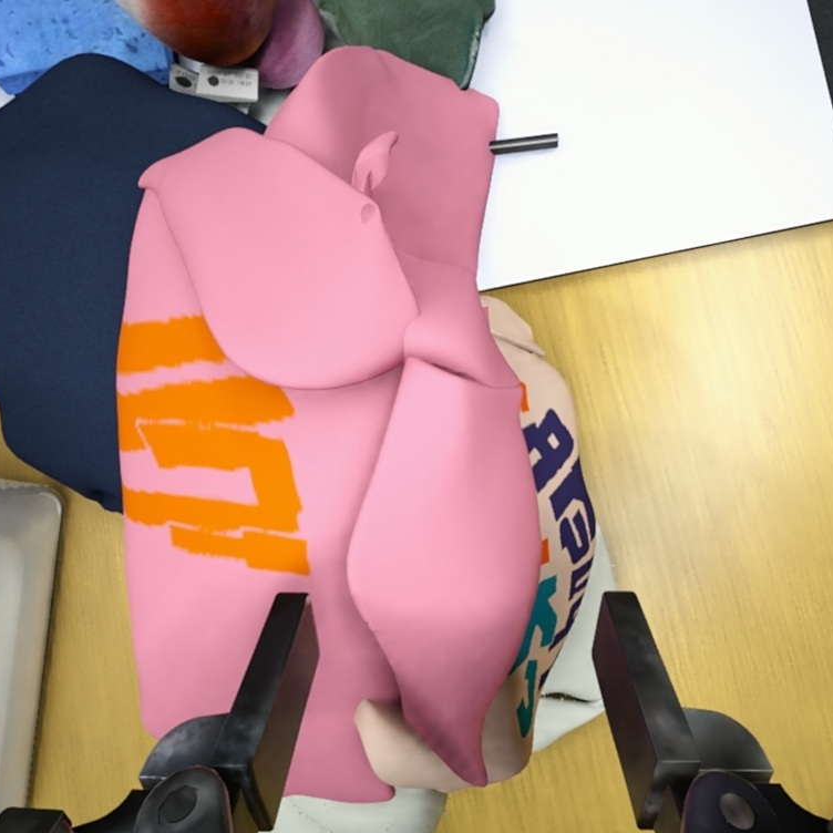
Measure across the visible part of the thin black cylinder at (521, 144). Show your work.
Actual span ≈ 3.6 cm
Opposite edges: (489, 148), (558, 140)
Span in pixels = √((558 - 489)² + (148 - 140)²) = 69 px
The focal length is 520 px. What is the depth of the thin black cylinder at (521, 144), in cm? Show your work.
Distance = focal length · actual span / span in pixels = 520 · 3.6 / 69 = 27.1 cm
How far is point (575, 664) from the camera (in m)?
0.244
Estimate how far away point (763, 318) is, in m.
0.263
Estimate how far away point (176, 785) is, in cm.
7.7
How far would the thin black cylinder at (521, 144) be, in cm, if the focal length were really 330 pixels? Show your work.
Distance = focal length · actual span / span in pixels = 330 · 3.6 / 69 = 17.2 cm
